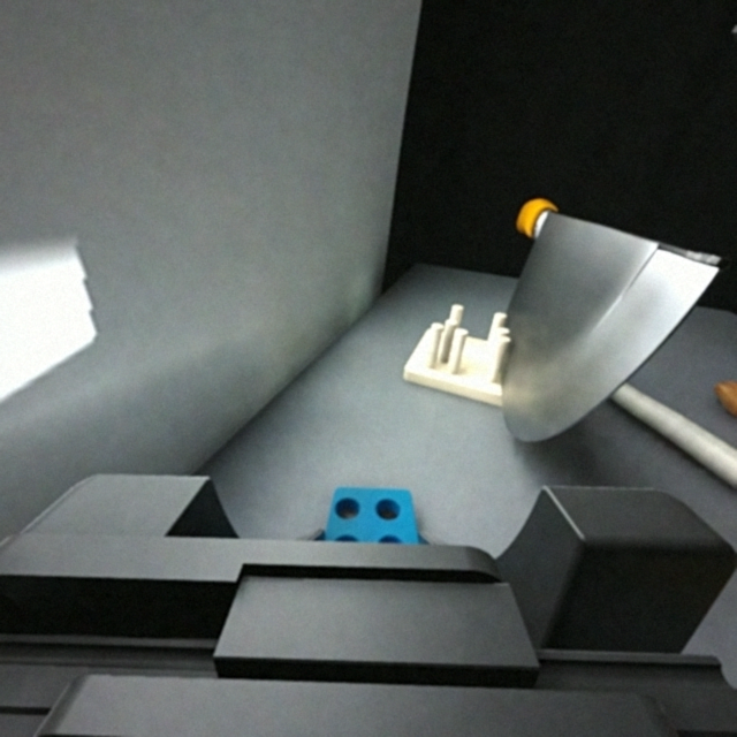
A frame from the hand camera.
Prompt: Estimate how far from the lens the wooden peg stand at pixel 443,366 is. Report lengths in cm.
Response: roughly 30 cm

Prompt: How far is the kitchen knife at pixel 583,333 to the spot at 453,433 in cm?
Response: roughly 12 cm

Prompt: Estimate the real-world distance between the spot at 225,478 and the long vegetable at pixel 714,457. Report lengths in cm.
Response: roughly 30 cm

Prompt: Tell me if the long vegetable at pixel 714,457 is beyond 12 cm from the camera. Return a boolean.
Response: true

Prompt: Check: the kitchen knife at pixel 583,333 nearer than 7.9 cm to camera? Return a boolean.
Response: false

